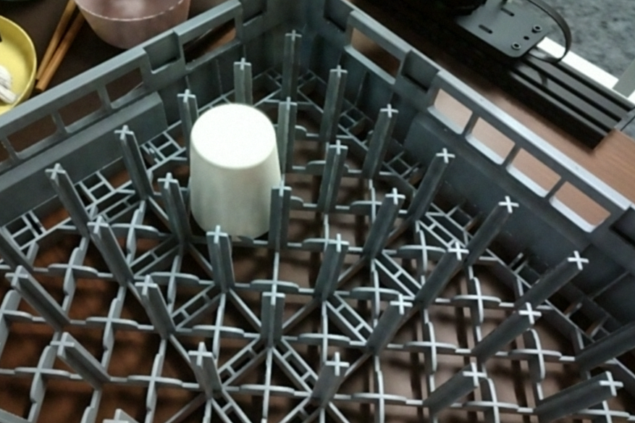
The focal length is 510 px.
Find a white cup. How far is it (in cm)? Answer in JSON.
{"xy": [221, 191], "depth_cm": 35.2}
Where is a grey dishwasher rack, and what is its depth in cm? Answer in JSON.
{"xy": [266, 35], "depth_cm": 47.8}
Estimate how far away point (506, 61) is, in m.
0.50
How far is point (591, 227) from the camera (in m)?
0.37
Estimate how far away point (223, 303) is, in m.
0.37
